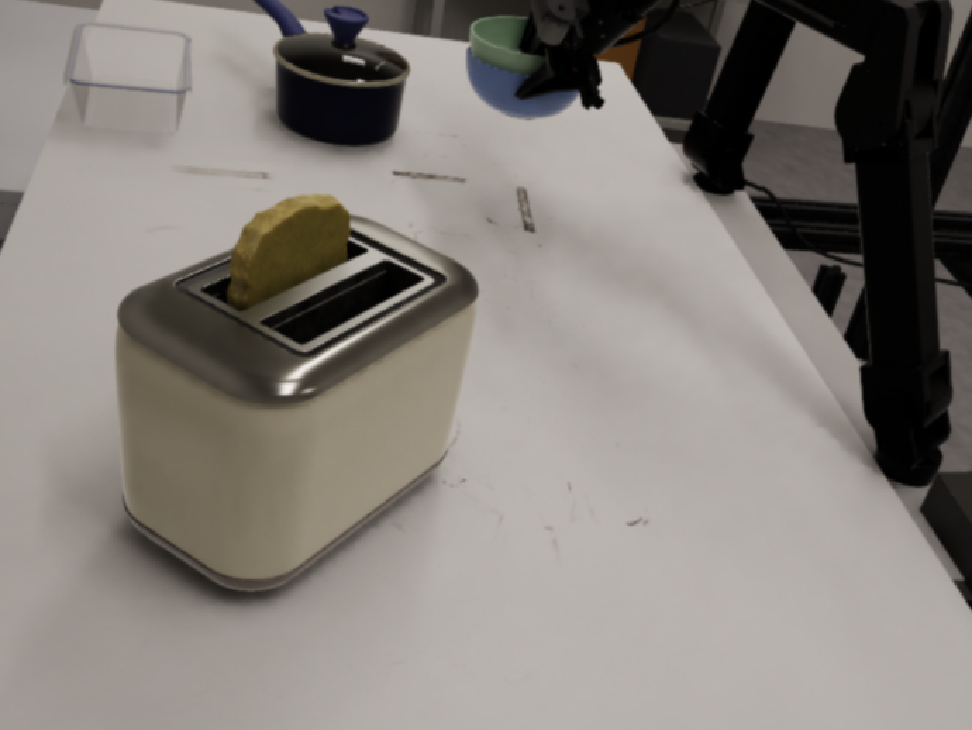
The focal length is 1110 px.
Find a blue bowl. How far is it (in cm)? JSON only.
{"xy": [490, 92], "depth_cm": 118.8}
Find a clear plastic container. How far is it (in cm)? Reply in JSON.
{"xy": [142, 71], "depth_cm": 129.5}
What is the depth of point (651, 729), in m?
0.745
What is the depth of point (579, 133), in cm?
158.6
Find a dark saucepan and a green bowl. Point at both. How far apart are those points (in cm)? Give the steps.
Dark saucepan: pixel (320, 112), depth ≈ 135.3 cm
Green bowl: pixel (489, 47), depth ≈ 116.4 cm
Offset in the image plane ≈ 21.7 cm
Depth offset = 135.3 − 116.4 = 18.9 cm
Total distance = √(offset in the image plane² + depth offset²) = √(21.7² + 18.9²) = 28.8 cm
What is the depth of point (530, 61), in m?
1.157
